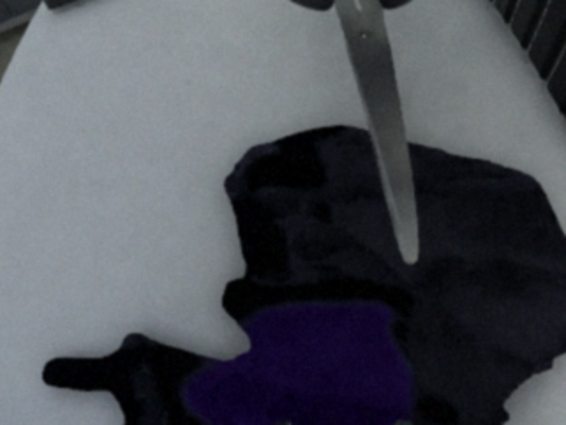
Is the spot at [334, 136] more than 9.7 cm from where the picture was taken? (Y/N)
Y
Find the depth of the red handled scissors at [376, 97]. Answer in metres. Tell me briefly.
The red handled scissors at [376, 97] appears at a camera distance of 0.114 m.
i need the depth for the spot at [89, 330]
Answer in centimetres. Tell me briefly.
The range from the camera to the spot at [89, 330] is 15.5 cm.
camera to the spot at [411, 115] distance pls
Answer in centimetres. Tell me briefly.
In this image, the depth of the spot at [411, 115] is roughly 19.5 cm.
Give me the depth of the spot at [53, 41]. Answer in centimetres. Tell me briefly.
In camera coordinates, the spot at [53, 41] has a depth of 27.0 cm.
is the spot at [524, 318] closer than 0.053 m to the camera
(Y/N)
N
